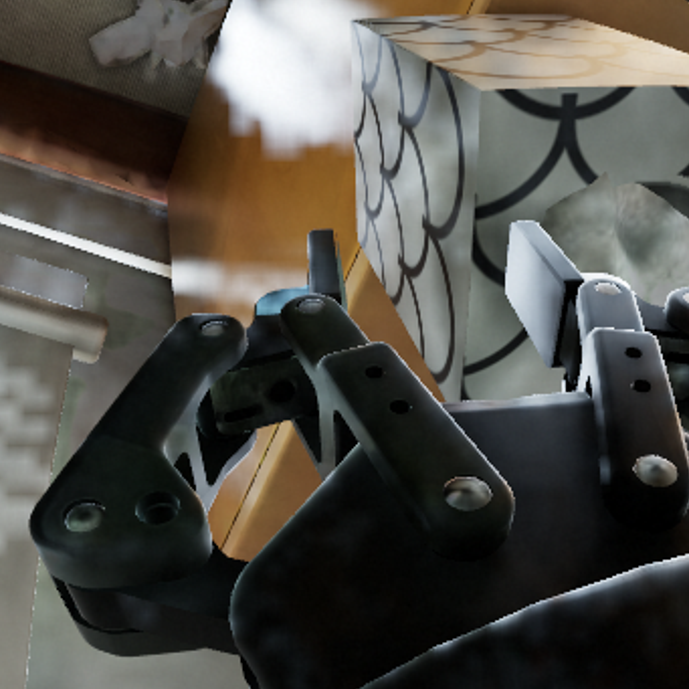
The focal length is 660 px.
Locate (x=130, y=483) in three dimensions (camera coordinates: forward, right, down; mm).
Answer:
(85, -29, 19)

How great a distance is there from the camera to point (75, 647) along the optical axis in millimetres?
404

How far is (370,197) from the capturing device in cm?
27.8

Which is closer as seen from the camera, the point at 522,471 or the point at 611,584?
the point at 611,584

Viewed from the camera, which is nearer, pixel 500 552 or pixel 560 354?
pixel 500 552

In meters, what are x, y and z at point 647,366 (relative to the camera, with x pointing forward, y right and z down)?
(0.098, 0.048, 0.004)

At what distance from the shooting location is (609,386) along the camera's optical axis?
0.309 ft

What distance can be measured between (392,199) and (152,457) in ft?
0.58

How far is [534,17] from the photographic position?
0.865ft

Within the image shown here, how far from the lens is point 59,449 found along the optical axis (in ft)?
1.83

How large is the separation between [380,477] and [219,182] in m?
0.65

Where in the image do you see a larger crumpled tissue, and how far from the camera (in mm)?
(160,27), 895 mm

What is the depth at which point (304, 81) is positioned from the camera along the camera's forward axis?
0.49 meters

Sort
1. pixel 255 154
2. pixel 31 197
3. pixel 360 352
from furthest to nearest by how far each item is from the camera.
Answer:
pixel 31 197 > pixel 255 154 > pixel 360 352

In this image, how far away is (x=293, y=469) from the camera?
1.311 feet

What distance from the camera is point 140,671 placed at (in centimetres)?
41.5

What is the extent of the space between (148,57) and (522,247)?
3.164ft

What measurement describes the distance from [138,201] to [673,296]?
1.07 meters
